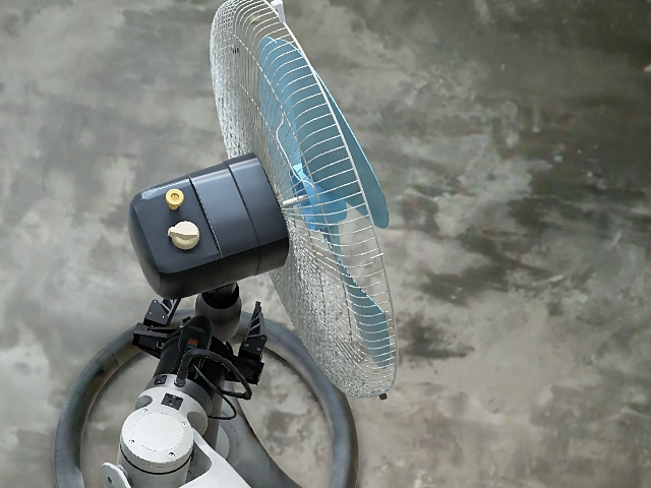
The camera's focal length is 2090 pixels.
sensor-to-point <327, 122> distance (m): 2.09
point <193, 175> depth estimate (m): 2.16
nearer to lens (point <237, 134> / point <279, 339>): point <237, 134>
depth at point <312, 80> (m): 2.08
